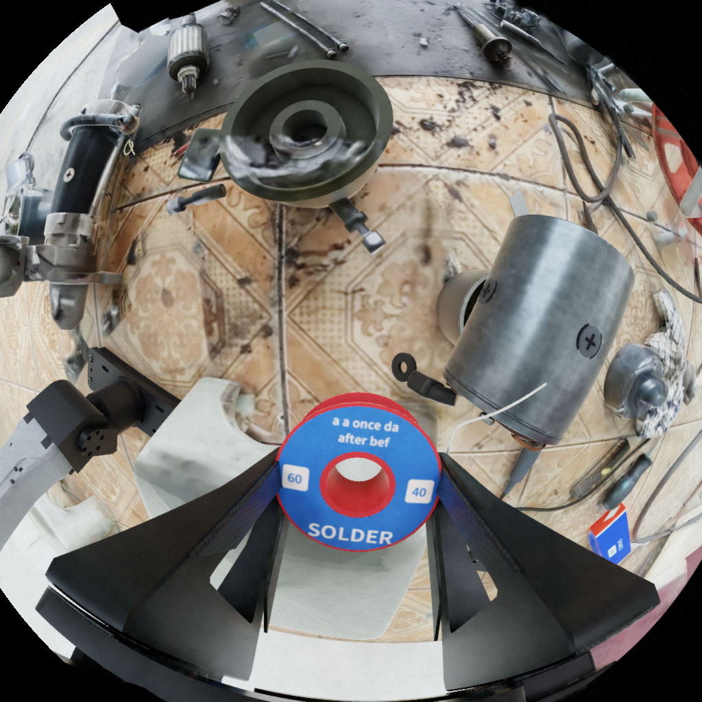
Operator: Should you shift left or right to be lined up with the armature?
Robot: Looks like left.
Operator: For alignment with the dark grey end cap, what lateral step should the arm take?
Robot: Best guess: 31.5 centimetres to the right.
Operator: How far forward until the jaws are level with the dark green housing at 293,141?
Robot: The dark green housing at 293,141 is 17.4 centimetres ahead.
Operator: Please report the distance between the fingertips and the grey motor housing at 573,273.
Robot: Looks like 12.1 centimetres.
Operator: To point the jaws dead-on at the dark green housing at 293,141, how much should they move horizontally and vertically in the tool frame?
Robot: In the end effector's frame, pointing the fingers straight at the dark green housing at 293,141 calls for a shift of 5.9 centimetres to the left and 15.9 centimetres up.
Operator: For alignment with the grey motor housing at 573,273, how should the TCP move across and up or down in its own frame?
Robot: Go 9.4 centimetres to the right and 6.6 centimetres up.
